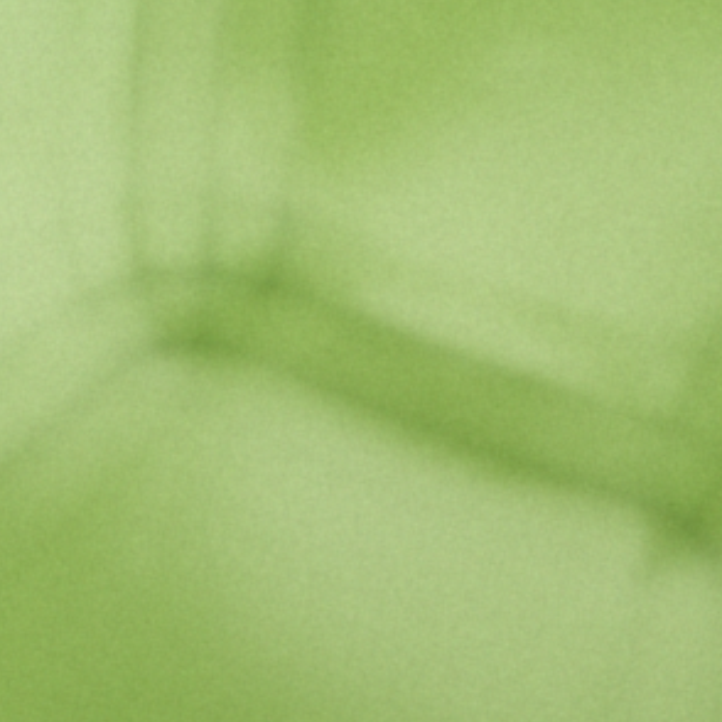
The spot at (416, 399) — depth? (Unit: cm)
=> Approx. 8.4 centimeters.
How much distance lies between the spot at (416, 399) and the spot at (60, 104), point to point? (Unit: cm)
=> Approx. 5.7 centimeters.
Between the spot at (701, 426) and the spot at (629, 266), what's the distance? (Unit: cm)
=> Approx. 2.3 centimeters.
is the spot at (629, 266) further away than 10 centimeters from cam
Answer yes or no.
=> No.
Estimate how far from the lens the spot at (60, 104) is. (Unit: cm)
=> Approx. 6.6 centimeters.
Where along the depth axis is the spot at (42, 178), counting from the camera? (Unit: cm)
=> Approx. 6.8 centimeters.
